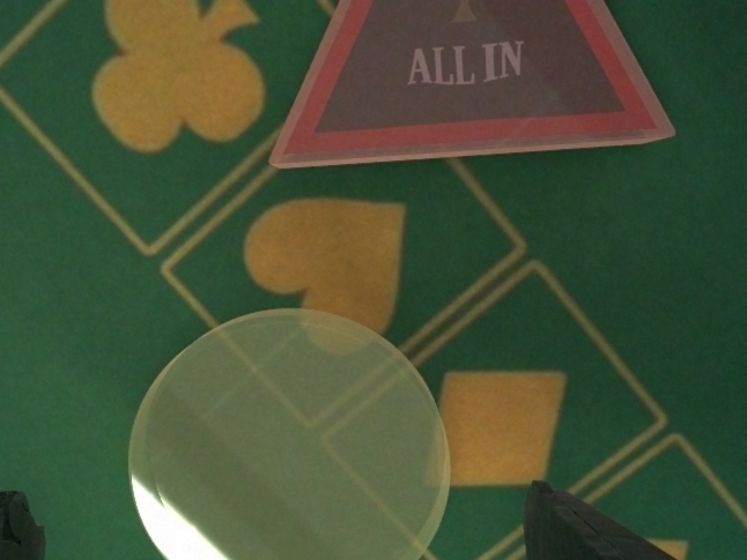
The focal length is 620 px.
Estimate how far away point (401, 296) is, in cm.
11.8
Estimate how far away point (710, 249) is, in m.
0.116
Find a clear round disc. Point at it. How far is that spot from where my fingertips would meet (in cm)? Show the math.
Where the fingertips would meet: pixel (285, 523), depth: about 9.8 cm
Clear round disc: pixel (310, 470), depth: about 11.4 cm
Forward = object depth - fingertip depth = 11.4 - 9.8 = 1.6 cm
Right of the fingertips: about 0.2 cm
Down from the fingertips: about -0.5 cm
Distance = sqrt(forward^2 + right^2 + down^2) = sqrt(1.6^2 + 0.2^2 + (-0.5)^2) = 1.7 cm
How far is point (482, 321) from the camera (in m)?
0.119
